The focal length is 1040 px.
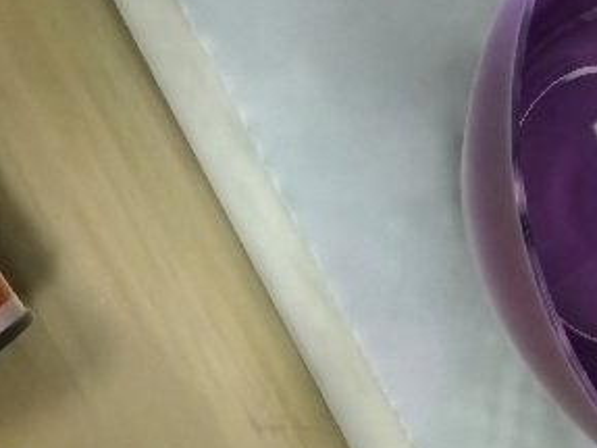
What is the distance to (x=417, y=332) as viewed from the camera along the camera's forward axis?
0.247 meters

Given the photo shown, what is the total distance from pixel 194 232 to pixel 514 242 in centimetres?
10.3

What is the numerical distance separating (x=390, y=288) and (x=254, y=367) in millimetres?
48

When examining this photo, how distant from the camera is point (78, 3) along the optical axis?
264mm

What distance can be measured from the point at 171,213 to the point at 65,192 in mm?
28

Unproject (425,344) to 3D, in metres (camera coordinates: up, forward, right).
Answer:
(-0.028, 0.248, 0.030)

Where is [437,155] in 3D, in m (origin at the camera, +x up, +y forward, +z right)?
(0.017, 0.255, 0.034)

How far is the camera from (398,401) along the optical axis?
24.4 centimetres

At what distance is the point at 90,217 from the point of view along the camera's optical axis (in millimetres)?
259

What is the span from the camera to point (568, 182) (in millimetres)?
266

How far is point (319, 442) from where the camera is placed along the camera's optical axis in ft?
0.909

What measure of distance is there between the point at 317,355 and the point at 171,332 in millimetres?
37

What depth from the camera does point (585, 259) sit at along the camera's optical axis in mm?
266

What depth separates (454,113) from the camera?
0.847 ft

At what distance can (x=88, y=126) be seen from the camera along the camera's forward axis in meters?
0.261

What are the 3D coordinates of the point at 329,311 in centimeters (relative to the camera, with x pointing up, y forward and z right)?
(-2.1, 24.6, 0.7)
